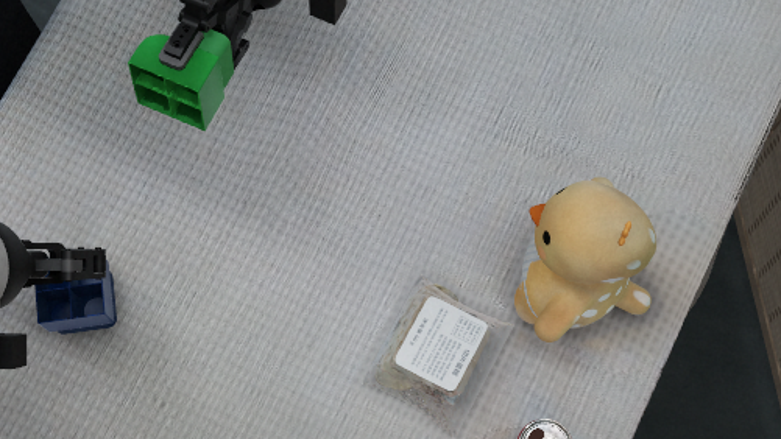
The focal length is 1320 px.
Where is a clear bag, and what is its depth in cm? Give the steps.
Location: (438, 349)
Endpoints: (411, 404), (465, 305)
Span in the image = √((465 - 411)² + (404 - 305)²) = 113 px
Real span ≈ 11.0 cm
Depth = focal length × real span / span in the image = 1320 × 11.0 / 113 = 128.5 cm
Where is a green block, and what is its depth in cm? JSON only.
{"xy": [178, 94], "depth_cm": 108.6}
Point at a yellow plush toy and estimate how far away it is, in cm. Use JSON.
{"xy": [582, 256], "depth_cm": 113.5}
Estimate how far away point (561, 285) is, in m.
1.21
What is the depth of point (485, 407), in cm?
128.1
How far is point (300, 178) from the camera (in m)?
1.34
